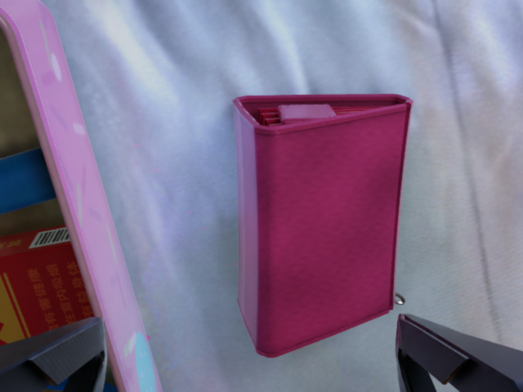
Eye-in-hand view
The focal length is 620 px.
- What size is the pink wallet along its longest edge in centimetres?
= 10.0
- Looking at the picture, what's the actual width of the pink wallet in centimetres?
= 6.7
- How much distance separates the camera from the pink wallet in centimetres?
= 23.5
